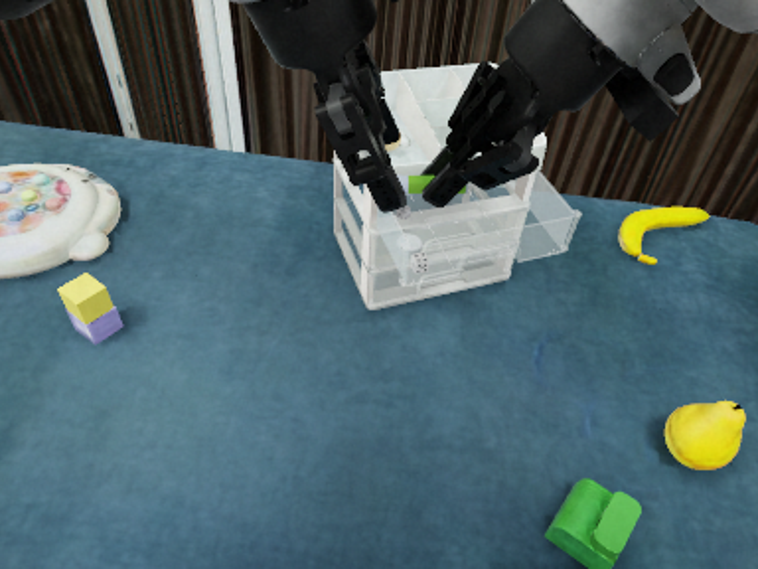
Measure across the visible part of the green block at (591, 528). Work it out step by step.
Actual size ≈ 7.0 cm
Opposite edges: (574, 557), (612, 494)
Apparent size = √((612 - 574)² + (557 - 494)²) = 74 px
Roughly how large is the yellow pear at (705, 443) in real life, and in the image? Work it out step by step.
Actual size ≈ 7.1 cm
Opposite edges: (705, 403), (705, 469)
Apparent size = 469 - 403 = 66 px
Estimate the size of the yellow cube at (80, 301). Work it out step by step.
Actual size ≈ 4.9 cm
Opposite edges: (67, 309), (106, 287)
Apparent size = √((106 - 67)² + (309 - 287)²) = 45 px
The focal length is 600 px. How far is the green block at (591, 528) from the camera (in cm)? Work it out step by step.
Distance = focal length · actual size / apparent size = 600 · 7.0 / 74 = 56.8 cm
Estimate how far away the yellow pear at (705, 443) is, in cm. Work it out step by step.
Distance = focal length · actual size / apparent size = 600 · 7.1 / 66 = 64.5 cm
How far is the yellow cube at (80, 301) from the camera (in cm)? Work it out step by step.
Distance = focal length · actual size / apparent size = 600 · 4.9 / 45 = 65.3 cm
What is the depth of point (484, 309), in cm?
79.6
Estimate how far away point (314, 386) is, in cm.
68.3
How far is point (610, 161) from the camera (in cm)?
109.3
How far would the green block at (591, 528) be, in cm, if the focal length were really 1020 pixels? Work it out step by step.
Distance = focal length · actual size / apparent size = 1020 · 7.0 / 74 = 96.5 cm
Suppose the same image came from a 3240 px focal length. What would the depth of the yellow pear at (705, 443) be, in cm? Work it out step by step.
Distance = focal length · actual size / apparent size = 3240 · 7.1 / 66 = 348.5 cm
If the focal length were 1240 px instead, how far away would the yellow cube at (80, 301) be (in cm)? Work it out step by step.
Distance = focal length · actual size / apparent size = 1240 · 4.9 / 45 = 135.0 cm
